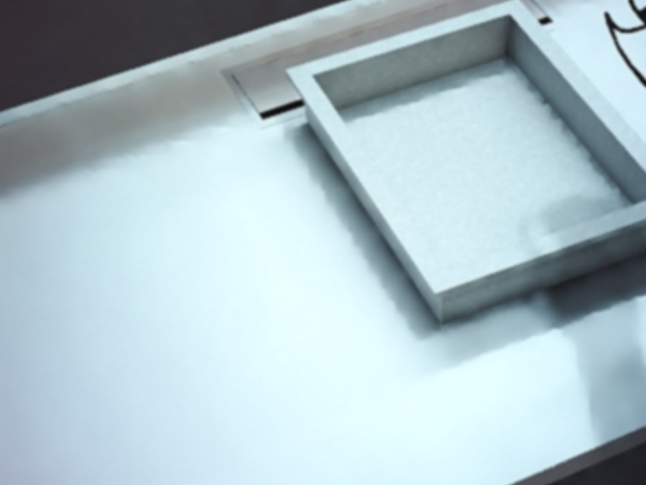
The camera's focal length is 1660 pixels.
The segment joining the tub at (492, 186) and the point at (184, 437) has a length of 0.4 m.
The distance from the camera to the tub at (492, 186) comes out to 1.7 m.
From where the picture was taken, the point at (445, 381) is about 1.6 m away.
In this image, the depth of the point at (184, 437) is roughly 1.5 m.
